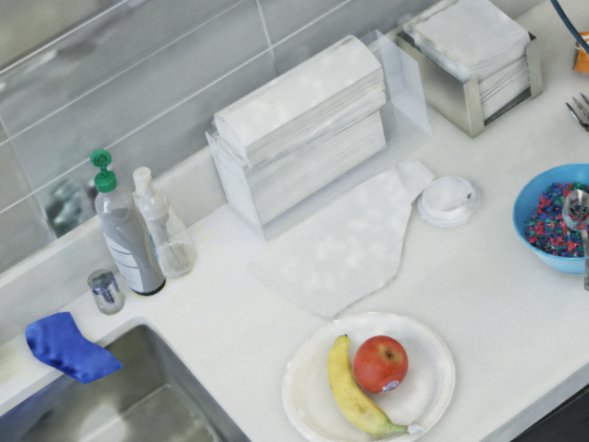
Length of the straight line joining the point at (114, 73) and the clear holder @ (404, 101)?

around 1.4 ft

Give me the direct distance from the square napkin @ (451, 30) to the point at (549, 69).

around 0.6 ft

From where this photo was taken, how far away is the white paper sheet @ (330, 272)?

around 7.4 ft

Give the 3D distance separating the white paper sheet @ (330, 272) and the folded paper towels @ (262, 114).

around 0.8 ft

What is the distance between the camera and the dish soap bottle @ (120, 220)?

around 7.2 ft

Find the depth of the folded paper towels @ (262, 114).

around 7.3 ft

How far does the camera sit from the clear holder @ (404, 101)?

around 7.7 ft

11 ft: is the point at (315, 120) farther than that from the camera? (yes/no)

no

